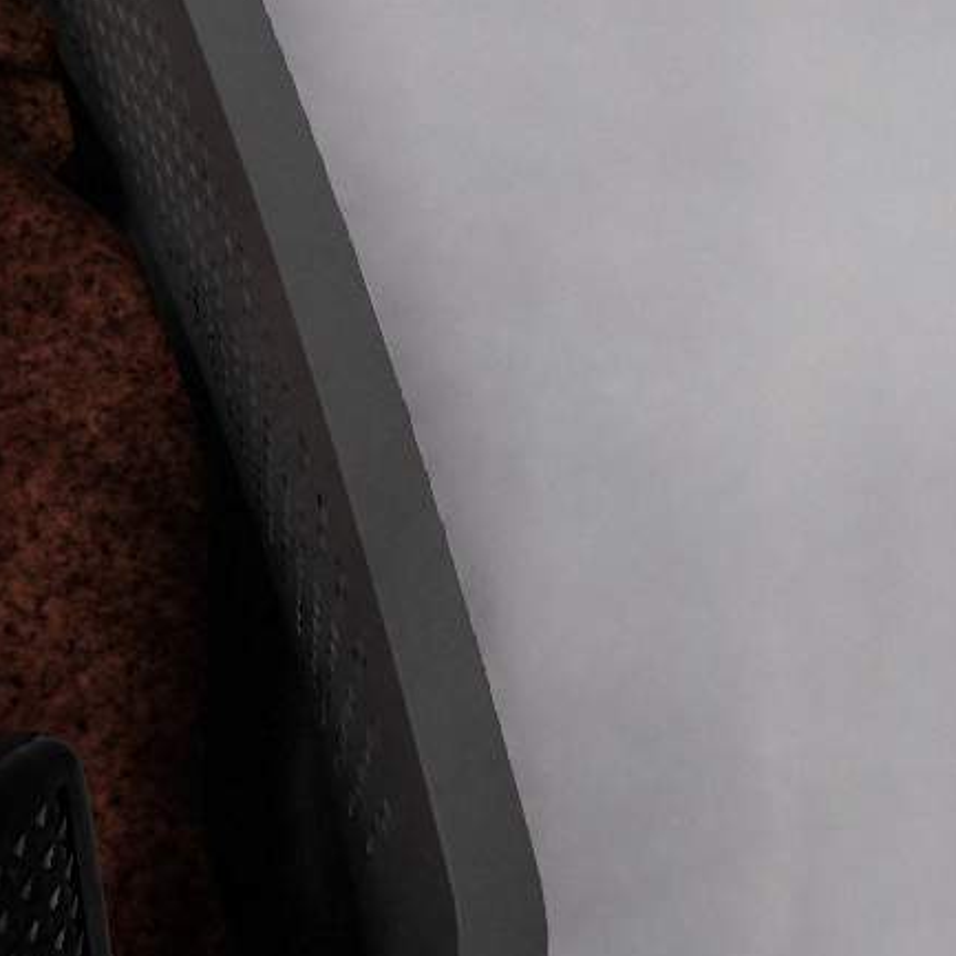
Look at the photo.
> does the gripper need to shift right to line up with the spot at (493, 511)
Answer yes or no.
No.
> Relative to the gripper, is the spot at (548, 12) on the left? Answer yes or no.
Yes.
> After a 60 cm push forward along its pointing axis, is the end effector still shy of the spot at (493, 511)? Answer yes or no.
No.
> How far forward until the jaws are level with the spot at (776, 952) in centimetres? Digits only.
21.4
> Q: in the gripper frame, how should the end effector translate to align with the spot at (776, 952) in centimetres? Digits only. Use signs: + is right and down.
(2.6, 17.2)
> How far does the arm still need to advance before the fingertips are even with the spot at (548, 12) in centimetres? Digits only.
37.1
